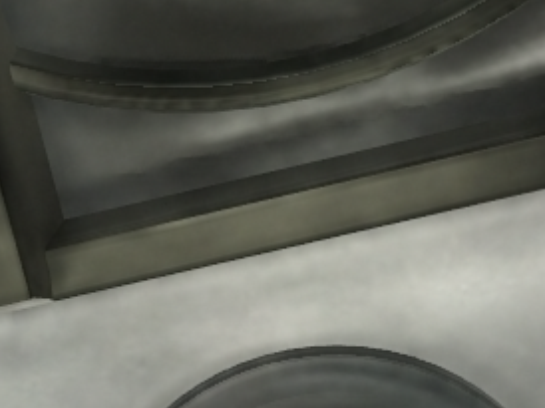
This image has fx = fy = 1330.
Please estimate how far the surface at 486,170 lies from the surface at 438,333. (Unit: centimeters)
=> Approximately 2.1cm.
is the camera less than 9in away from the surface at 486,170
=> Yes.
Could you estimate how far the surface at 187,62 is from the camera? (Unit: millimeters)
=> Approximately 125mm.
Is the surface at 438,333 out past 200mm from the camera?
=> No.
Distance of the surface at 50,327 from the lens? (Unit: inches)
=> Approximately 5.1in.
